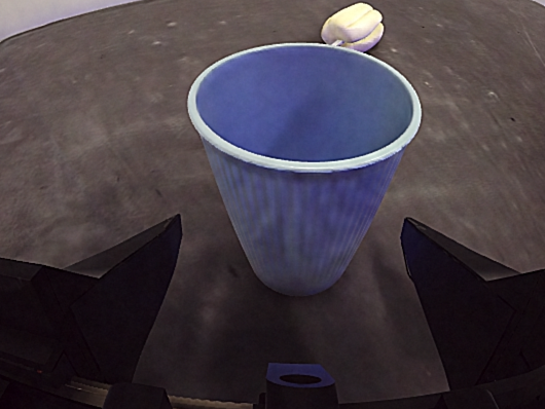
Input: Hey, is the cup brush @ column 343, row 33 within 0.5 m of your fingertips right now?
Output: Yes
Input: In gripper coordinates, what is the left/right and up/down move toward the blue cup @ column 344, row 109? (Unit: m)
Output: Right 0.026 m, up 0.040 m
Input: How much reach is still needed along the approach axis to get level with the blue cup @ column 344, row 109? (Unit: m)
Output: 0.044 m
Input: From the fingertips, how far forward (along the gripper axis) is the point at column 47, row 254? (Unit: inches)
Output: 1.5 in
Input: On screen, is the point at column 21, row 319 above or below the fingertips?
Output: Below
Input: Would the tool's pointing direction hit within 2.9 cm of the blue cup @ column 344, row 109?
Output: No
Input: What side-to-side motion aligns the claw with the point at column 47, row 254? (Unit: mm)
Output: Left 159 mm
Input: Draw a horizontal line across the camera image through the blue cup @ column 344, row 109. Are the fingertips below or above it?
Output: Below
